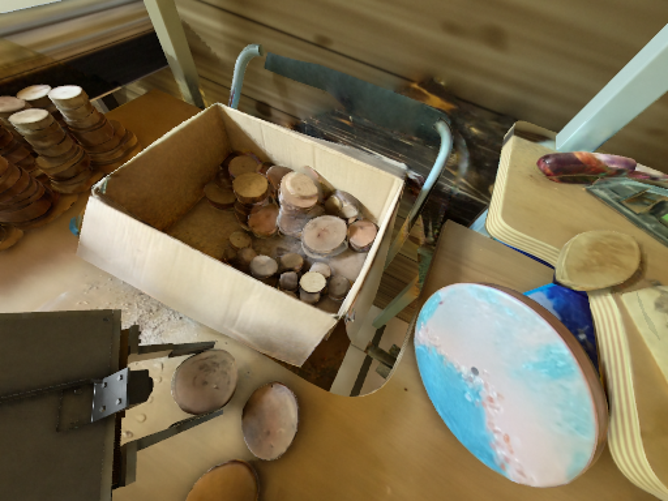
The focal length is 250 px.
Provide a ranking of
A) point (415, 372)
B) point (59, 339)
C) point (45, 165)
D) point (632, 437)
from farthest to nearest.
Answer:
1. point (45, 165)
2. point (415, 372)
3. point (59, 339)
4. point (632, 437)

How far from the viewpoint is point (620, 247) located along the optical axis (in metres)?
0.23

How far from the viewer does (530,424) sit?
0.20m

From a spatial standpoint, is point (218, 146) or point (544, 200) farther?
point (218, 146)

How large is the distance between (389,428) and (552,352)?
0.19 metres

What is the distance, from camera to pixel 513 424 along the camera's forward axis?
214 millimetres

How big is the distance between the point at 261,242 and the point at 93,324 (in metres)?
0.28

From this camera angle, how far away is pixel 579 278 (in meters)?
0.20

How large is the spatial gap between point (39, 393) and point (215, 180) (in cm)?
39.2

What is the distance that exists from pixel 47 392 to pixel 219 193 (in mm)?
372

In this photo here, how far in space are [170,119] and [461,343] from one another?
2.160ft

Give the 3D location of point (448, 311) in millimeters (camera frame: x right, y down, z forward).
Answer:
(128, 68, 275)

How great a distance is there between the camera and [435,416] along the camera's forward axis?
0.30 metres

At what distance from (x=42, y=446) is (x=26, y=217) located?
1.150 feet

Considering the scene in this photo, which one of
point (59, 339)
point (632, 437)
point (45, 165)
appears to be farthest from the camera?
point (45, 165)

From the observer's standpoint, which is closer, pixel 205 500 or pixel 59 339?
pixel 59 339

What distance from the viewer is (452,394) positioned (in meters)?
0.27

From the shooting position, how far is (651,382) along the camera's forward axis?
17.4 cm

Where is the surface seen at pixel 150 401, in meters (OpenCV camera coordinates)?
(-0.206, 0.169, 0.275)

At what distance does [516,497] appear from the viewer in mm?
270

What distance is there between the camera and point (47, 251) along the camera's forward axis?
1.134 ft

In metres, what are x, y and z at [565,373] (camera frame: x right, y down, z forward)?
(0.172, 0.091, 0.182)

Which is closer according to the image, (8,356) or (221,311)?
(8,356)
